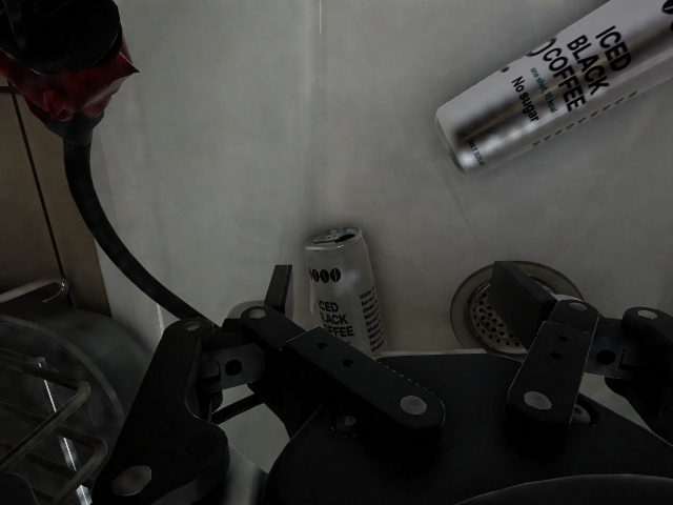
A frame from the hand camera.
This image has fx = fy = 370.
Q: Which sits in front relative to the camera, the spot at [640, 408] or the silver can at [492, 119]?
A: spot at [640, 408]
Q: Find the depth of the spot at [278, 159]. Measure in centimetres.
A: 28.8
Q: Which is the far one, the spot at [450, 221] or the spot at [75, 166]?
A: spot at [450, 221]
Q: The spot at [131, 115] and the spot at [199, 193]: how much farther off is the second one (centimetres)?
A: 5.2
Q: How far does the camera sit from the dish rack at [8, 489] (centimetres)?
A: 10.5
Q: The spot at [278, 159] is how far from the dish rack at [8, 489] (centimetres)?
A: 23.7
